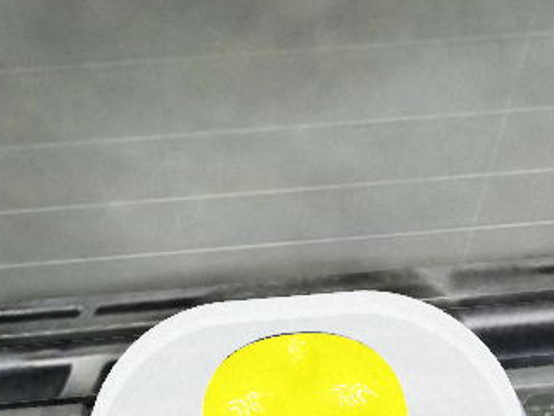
| the spot at 389,375 depth value | 13.6 in. |
| the spot at 339,406 → the spot at 52,68 length | 8.9 in. |
| the spot at 522,249 rearward offset from the spot at 339,406 | 4.8 in. |
| range to the spot at 280,385 | 13.4 in. |
